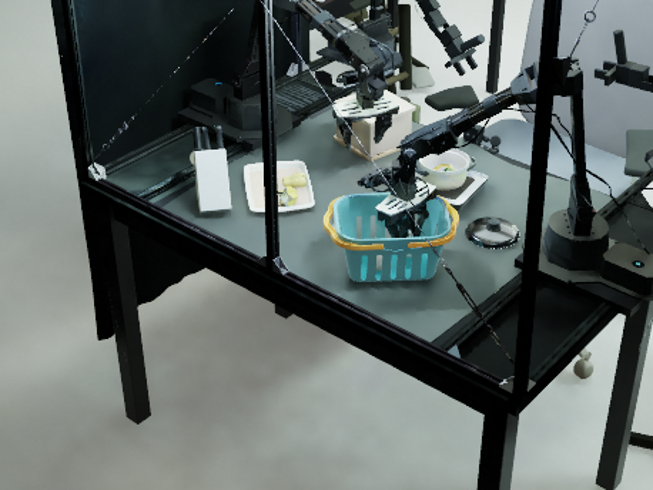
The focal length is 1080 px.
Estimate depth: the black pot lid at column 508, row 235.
2.37 meters
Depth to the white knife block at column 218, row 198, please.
2.45 meters
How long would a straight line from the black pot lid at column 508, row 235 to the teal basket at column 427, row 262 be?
0.25 meters
